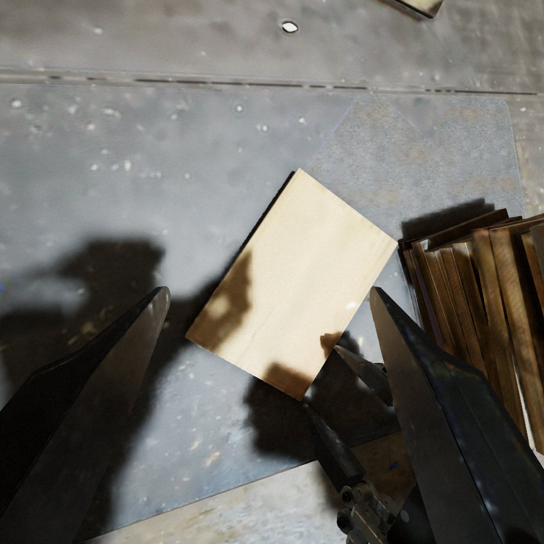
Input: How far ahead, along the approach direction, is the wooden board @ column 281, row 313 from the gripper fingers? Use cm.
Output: Approx. 9.6 centimeters.
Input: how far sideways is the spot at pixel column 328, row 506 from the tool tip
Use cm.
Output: It comes to 4.6 centimeters to the right.
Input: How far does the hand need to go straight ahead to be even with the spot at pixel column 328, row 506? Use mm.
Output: Around 20 millimeters forward.
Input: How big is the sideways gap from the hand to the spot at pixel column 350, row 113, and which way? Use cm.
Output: Just about 7.0 centimeters to the right.
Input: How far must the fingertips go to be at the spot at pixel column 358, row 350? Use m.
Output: About 0.211 meters.
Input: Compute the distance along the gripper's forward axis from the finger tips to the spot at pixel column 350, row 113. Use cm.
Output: About 24.5 centimeters along the axis.
